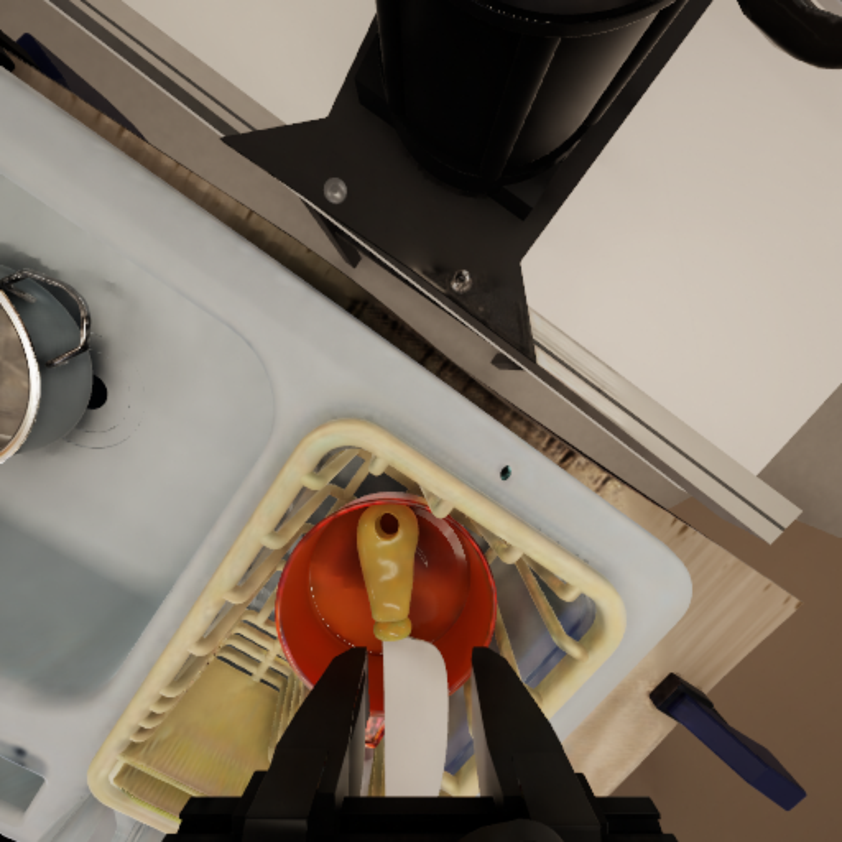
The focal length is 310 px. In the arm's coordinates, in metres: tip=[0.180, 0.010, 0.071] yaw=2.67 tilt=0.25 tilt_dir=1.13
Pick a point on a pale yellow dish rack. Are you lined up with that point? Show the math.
Pale yellow dish rack: pixel (244, 726)
Going straight down, the gripper lands at: (419, 585)
Error right in the picture: about -0.081 m
Error up in the picture: about -0.057 m
Picture right, in the arm's axes = (cos(yaw), sin(yaw)) = (cos(2.67), sin(2.67)) = (-0.891, 0.454)
Picture up, in the arm's axes = (-sin(yaw), cos(yaw)) = (-0.454, -0.891)
Move = error right * picture right + error up * picture up = -0.081 * (-0.891, 0.454) + (-0.057) * (-0.454, -0.891) = (0.098, 0.014) m
Goal = tip + move = (0.180, 0.010) + (0.098, 0.014) = (0.278, 0.024) m
Length of the move = sqrt(0.098^2 + 0.014^2) = 0.099 m
Lined up (within 0.02 m)? 0.099 >= 0.02, so no
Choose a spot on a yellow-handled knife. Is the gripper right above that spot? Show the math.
Yellow-handled knife: pixel (418, 724)
Going straight down, the gripper lands at: (419, 585)
Error right in the picture: about -0.001 m
Error up in the picture: about -0.035 m
Picture right, in the arm's axes = (cos(yaw), sin(yaw)) = (cos(2.67), sin(2.67)) = (-0.891, 0.454)
Picture up, in the arm's axes = (-sin(yaw), cos(yaw)) = (-0.454, -0.891)
Move = error right * picture right + error up * picture up = -0.001 * (-0.891, 0.454) + (-0.035) * (-0.454, -0.891) = (0.017, 0.031) m
Goal = tip + move = (0.180, 0.010) + (0.017, 0.031) = (0.197, 0.041) m
Length of the move = sqrt(0.017^2 + 0.031^2) = 0.035 m
Lined up (within 0.02 m)? 0.035 >= 0.02, so no
